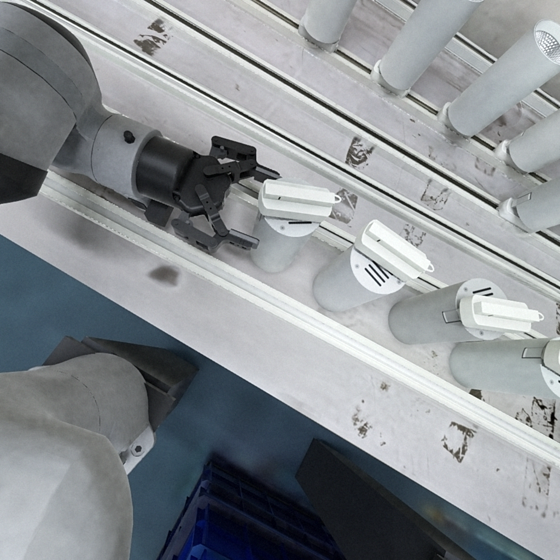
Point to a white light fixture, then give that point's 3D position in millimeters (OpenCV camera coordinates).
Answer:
(533, 357), at (313, 95, 399)

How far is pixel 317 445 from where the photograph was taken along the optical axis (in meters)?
1.082

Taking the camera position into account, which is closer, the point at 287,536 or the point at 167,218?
the point at 167,218

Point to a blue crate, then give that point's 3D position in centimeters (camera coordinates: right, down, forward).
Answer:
(229, 502), at (-12.4, 54.8, 79.6)

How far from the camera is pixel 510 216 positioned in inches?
23.54

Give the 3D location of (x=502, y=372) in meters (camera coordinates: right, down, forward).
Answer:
(0.302, 0.125, 0.439)

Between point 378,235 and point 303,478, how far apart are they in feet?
3.193

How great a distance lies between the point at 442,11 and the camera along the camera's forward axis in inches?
18.49

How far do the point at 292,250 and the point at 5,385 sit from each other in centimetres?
30.9

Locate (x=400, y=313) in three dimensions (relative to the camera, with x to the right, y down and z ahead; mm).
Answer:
(188, 52, 505)

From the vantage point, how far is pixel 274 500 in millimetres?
980

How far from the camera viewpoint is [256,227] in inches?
16.43

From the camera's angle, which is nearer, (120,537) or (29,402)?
(120,537)

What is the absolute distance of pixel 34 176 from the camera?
29.6 cm

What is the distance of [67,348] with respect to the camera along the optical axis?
43.1 cm

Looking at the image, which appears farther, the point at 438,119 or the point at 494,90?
the point at 438,119

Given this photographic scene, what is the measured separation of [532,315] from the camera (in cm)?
35.9

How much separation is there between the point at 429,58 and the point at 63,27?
526 millimetres

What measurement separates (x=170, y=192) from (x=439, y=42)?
48.6cm
